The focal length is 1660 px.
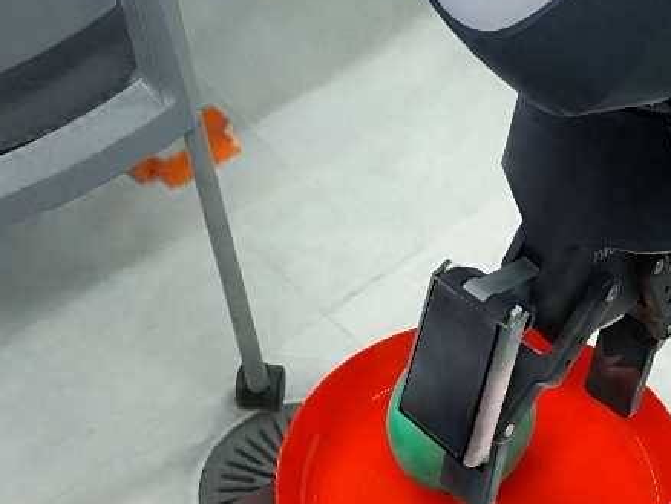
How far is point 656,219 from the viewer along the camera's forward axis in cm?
51.1

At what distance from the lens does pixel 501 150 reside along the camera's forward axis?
2.069 meters

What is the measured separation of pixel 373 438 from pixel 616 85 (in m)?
0.447

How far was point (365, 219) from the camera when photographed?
2.000 meters

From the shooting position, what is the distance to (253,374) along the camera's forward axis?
172.4 cm

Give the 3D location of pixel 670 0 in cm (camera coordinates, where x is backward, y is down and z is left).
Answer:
(-31.2, -4.7, -6.3)

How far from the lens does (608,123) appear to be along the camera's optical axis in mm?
495

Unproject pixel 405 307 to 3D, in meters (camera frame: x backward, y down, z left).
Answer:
(-1.904, 0.063, -0.080)

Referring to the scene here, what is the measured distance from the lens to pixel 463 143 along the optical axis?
2.081m

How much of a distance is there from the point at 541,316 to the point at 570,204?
4.6 centimetres

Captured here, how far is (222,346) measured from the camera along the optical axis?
1.877m

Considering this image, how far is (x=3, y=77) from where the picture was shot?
1.490m

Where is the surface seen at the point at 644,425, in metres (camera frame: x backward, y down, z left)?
(-0.757, 0.078, -0.140)

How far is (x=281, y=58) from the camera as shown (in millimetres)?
2208
